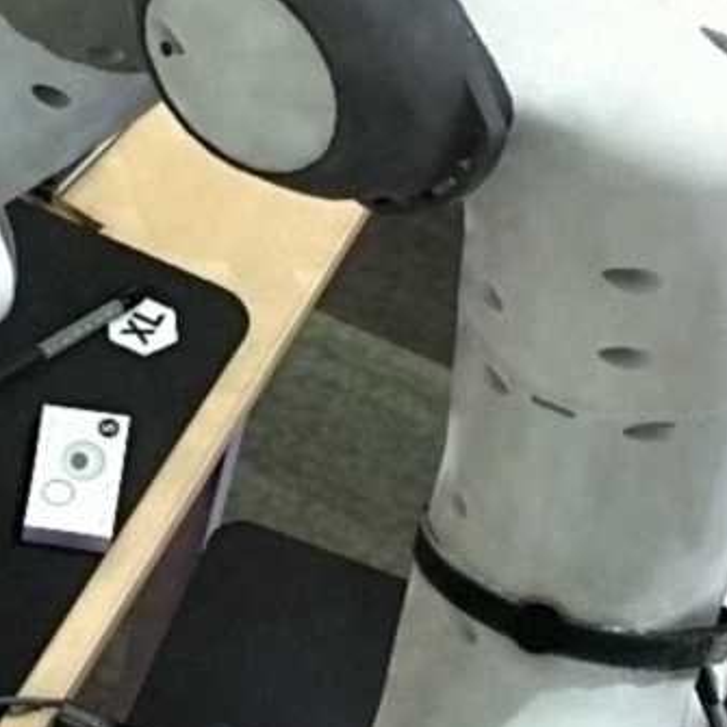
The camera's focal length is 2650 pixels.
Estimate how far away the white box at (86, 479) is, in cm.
147.6
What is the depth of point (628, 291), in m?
0.801
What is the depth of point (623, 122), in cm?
77.6
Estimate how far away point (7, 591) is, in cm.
145.1
